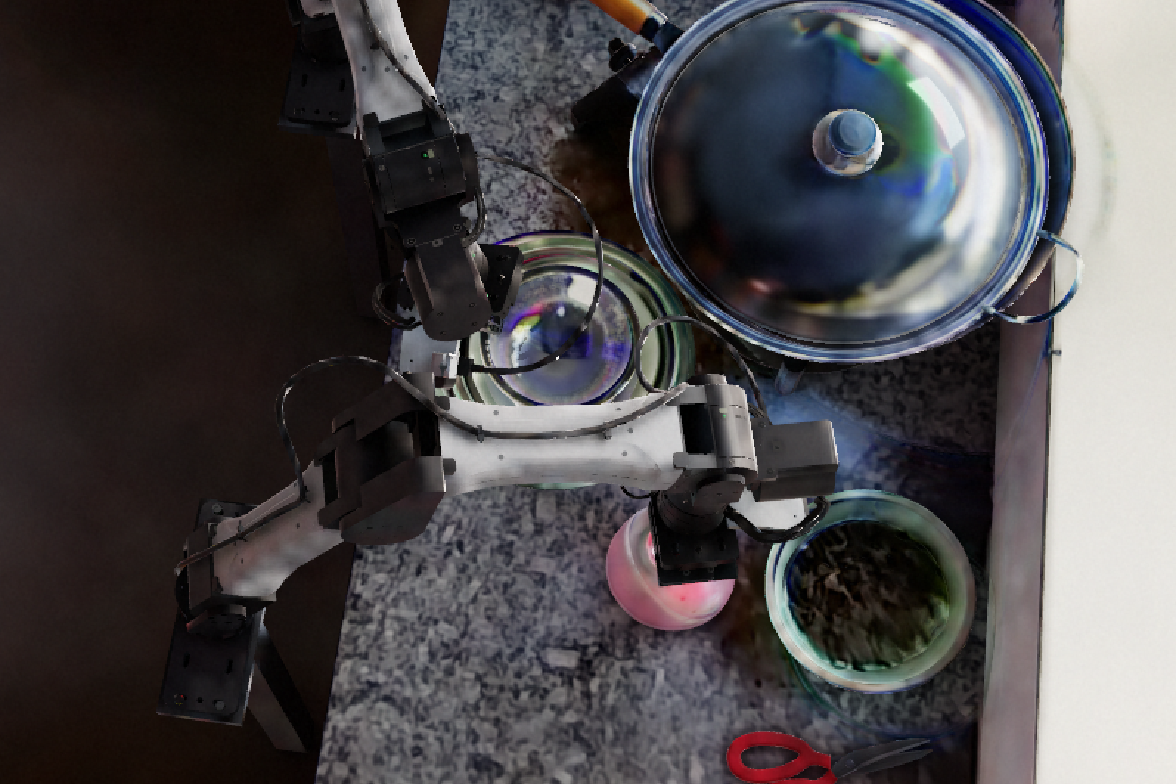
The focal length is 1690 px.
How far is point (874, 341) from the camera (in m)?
1.459
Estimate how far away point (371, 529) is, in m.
1.245
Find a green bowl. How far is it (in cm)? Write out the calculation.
Location: (844, 505)
Opposite edges: (800, 662), (946, 525)
Size in the image = √((946 - 800)² + (662 - 525)²) = 200 px
Real size ≈ 18.8 cm
Depth = focal length × real size / size in the image = 1690 × 18.8 / 200 = 158.9 cm
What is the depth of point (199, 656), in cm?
156.2
